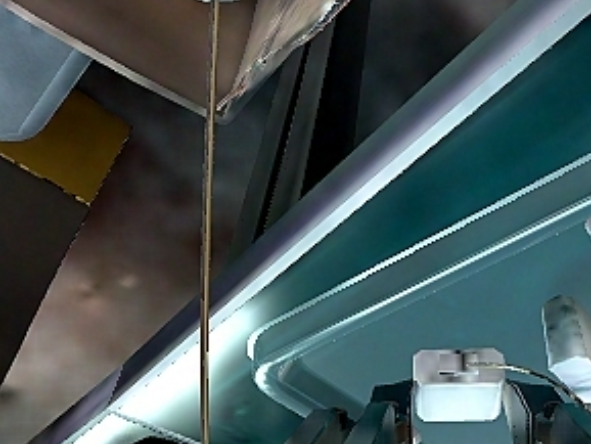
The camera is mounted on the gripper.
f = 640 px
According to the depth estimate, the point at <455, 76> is 186 millimeters from the camera.
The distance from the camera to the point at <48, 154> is 1015 millimeters.
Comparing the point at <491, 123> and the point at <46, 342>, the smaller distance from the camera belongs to the point at <491, 123>.
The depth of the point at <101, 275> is 1455 millimeters.
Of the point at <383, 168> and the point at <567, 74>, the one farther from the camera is the point at <383, 168>.
